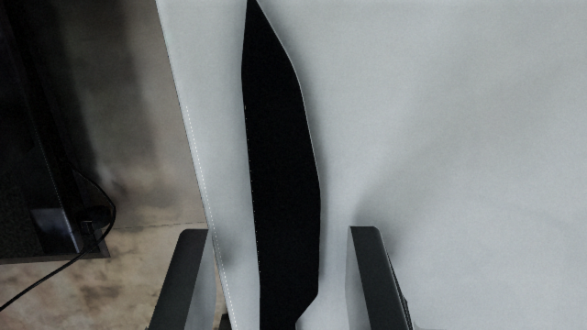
farthest of pixel column 430, row 220 and pixel column 9, row 228: Pixel column 9, row 228
farthest of pixel column 314, row 78 and pixel column 122, row 216: Pixel column 122, row 216
farthest of the black knife @ column 278, row 97 and pixel column 1, row 44: Pixel column 1, row 44
depth to pixel column 215, row 63: 9.0 centimeters
pixel column 431, row 46 distance to camera: 8.7 centimeters
point-to-point distance pixel column 1, row 44–the black knife @ column 278, row 97: 92.1 centimeters
point-to-point distance pixel column 314, row 78–pixel column 122, row 216: 115.4 centimeters
